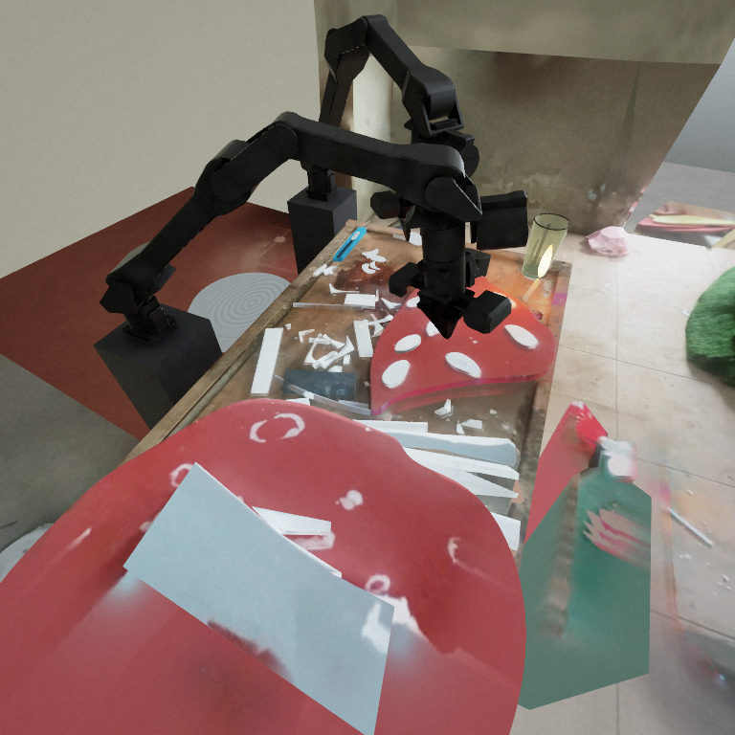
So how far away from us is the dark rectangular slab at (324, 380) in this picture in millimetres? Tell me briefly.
634 mm, roughly.

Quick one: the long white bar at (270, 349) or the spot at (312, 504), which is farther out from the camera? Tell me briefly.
the long white bar at (270, 349)

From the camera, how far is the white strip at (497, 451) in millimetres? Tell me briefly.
Somewhere near 536 mm.

